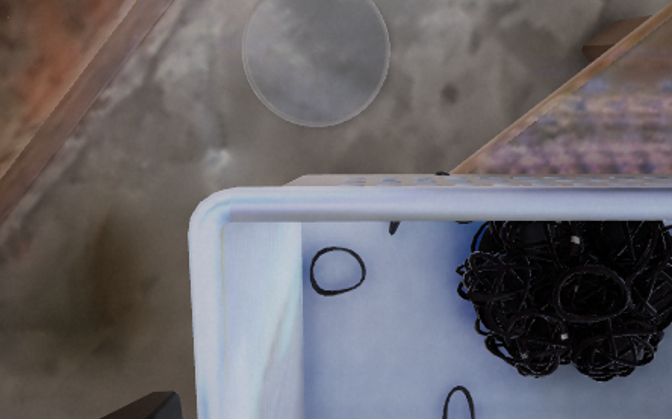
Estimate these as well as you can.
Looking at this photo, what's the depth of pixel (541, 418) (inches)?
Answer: Maybe 9.5 inches.
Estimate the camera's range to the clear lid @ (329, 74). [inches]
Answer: 14.9 inches.
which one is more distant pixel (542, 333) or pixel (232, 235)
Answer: Pixel (542, 333), by depth.
